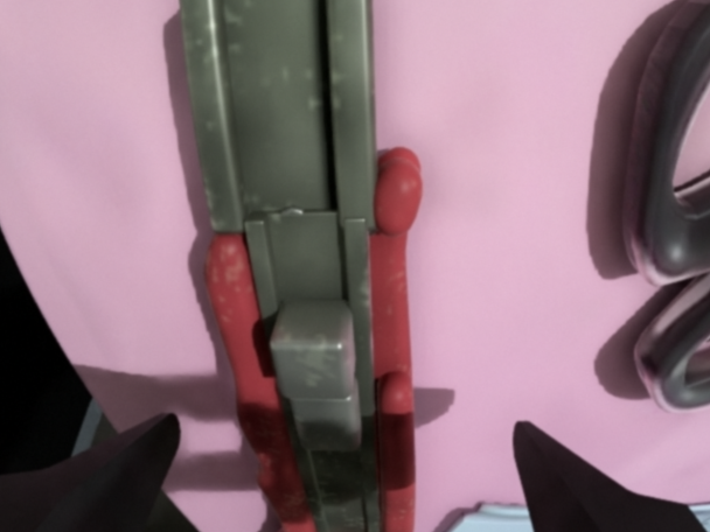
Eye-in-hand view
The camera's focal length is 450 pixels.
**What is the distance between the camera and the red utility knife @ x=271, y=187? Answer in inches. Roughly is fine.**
About 2 inches from the camera.

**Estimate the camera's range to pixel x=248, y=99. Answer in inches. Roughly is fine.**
It's roughly 2 inches from the lens.

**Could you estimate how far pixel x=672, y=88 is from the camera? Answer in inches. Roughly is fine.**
2 inches, roughly.

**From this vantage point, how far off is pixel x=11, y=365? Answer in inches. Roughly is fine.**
That's 9 inches.

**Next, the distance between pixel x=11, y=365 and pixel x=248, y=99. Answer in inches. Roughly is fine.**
11 inches or so.

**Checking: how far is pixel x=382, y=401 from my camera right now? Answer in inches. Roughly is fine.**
Approximately 3 inches.

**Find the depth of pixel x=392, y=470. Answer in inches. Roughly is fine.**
About 3 inches from the camera.

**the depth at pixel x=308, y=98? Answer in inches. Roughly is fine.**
I'd estimate 2 inches.

